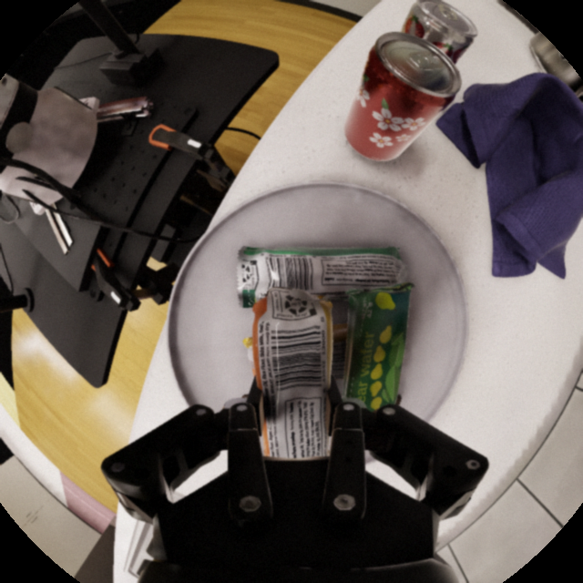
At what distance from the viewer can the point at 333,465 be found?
6.3cm

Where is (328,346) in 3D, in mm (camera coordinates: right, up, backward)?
(19, -28, -125)

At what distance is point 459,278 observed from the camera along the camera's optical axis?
0.178m

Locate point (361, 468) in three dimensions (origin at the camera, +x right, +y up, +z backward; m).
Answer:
(0.021, -0.054, -0.060)

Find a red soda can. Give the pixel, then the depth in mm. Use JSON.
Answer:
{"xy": [377, 128], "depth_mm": 134}

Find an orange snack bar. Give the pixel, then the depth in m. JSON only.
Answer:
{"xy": [290, 311], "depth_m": 0.124}

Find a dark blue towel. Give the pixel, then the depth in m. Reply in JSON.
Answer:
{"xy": [541, 214], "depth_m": 0.139}

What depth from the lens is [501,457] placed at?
0.725ft

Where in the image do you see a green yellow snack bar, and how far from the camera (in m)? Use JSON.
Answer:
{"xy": [376, 336], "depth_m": 0.153}

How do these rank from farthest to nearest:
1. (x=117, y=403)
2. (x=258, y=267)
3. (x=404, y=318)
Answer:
(x=117, y=403), (x=258, y=267), (x=404, y=318)

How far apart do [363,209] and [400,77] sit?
11.0cm

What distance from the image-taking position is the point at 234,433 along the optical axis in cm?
7.9

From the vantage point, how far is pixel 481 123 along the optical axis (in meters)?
0.146

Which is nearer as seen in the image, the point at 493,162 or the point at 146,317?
the point at 493,162

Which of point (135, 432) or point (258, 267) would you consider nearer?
point (258, 267)

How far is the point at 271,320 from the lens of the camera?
0.122 meters

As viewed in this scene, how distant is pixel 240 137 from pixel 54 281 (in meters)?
1.020

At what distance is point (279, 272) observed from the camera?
168 millimetres

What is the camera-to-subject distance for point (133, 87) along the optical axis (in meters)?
0.250

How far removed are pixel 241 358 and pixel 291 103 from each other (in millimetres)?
234

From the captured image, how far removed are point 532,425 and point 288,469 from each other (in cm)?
43.8
